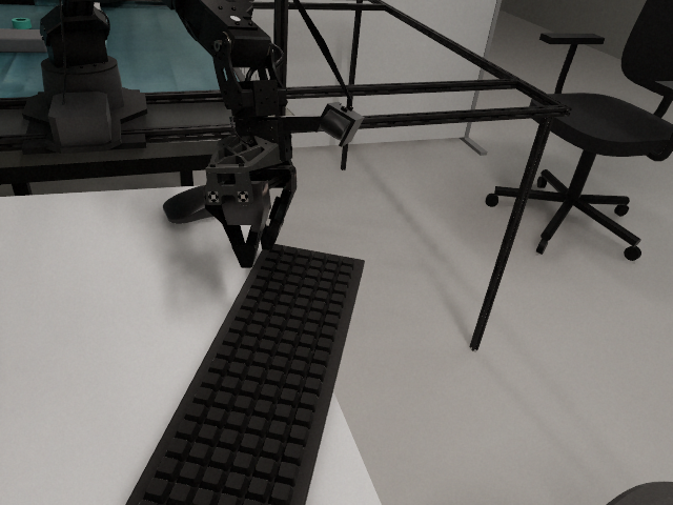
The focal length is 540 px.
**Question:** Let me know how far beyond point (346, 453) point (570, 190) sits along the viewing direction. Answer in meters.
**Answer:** 1.74

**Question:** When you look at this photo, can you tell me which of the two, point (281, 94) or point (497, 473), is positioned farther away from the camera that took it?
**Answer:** point (497, 473)

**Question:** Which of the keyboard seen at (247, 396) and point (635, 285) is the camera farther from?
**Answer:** point (635, 285)

